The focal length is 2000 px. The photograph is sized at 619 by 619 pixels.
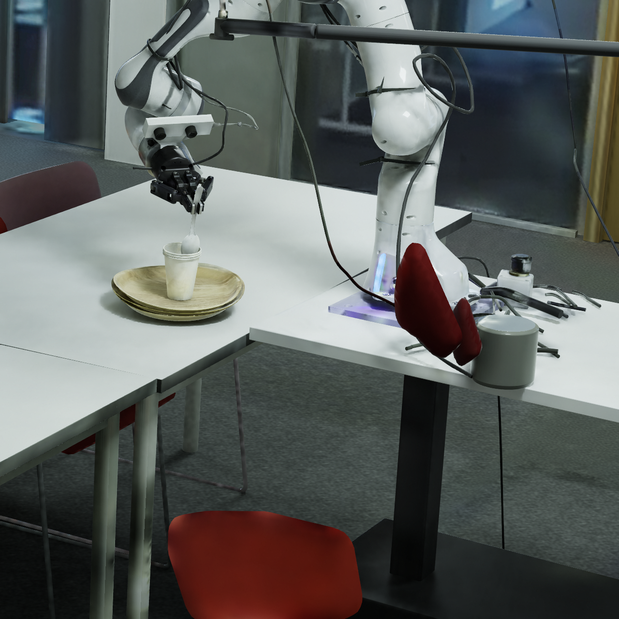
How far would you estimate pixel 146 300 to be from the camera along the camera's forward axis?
3773mm

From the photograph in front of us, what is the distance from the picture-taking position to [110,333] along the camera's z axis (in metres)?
3.65

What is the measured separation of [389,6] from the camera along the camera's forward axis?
3678 mm

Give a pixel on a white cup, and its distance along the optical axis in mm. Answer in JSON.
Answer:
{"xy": [182, 277], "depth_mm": 3769}

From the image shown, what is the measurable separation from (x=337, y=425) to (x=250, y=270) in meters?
1.36

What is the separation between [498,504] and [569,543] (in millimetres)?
266

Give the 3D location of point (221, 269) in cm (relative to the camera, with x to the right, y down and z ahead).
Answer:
(-17.3, -7.9, 390.9)

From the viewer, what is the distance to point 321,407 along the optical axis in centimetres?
553.7

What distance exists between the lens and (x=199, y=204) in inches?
146.65

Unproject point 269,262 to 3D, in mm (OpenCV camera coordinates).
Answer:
(-83, -98, 4181)

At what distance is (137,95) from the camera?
380.7 cm

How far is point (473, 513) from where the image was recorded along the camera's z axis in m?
4.87

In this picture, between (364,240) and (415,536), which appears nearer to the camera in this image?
(415,536)

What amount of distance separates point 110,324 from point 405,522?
28.35 inches

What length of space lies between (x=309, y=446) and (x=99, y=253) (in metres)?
1.25

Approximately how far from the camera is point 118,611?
4.22m

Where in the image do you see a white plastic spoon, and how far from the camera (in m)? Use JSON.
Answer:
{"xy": [188, 243], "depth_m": 3.768}

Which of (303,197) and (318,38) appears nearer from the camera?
(318,38)

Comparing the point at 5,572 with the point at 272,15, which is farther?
the point at 5,572
